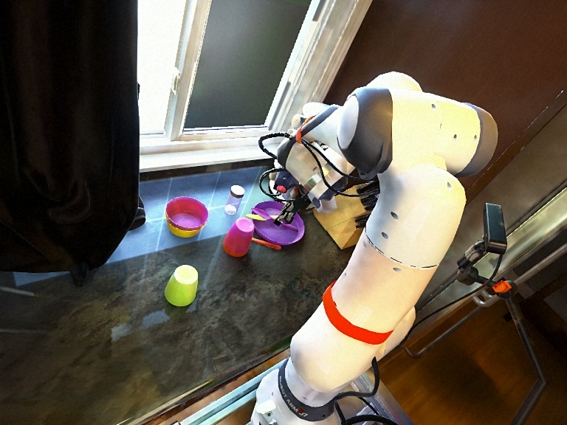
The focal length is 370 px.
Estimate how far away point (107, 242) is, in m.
0.86
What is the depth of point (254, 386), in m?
0.85
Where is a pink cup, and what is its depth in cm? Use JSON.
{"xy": [243, 232], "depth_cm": 100.4}
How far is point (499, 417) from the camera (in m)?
2.13
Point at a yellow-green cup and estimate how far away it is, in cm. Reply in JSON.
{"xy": [181, 294], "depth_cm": 86.5}
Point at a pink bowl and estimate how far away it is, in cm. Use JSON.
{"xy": [183, 215], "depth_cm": 107.8}
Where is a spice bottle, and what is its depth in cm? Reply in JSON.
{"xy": [229, 208], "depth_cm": 115.2}
